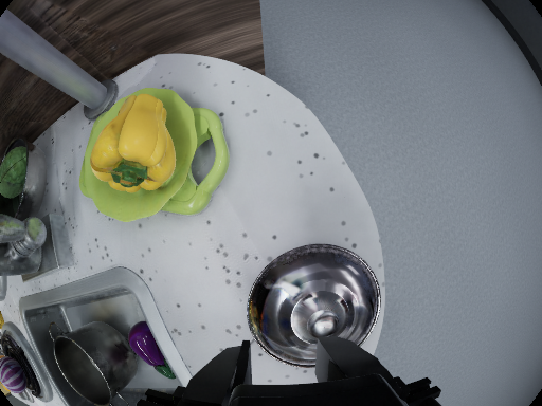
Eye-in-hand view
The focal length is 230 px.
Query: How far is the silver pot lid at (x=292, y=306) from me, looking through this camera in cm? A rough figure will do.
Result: around 12cm
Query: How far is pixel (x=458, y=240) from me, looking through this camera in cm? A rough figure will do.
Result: around 66cm
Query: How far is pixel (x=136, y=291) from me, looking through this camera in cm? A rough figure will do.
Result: around 14cm
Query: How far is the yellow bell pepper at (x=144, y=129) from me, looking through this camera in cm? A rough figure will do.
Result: around 9cm
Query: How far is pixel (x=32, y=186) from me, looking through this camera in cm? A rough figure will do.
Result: around 13cm
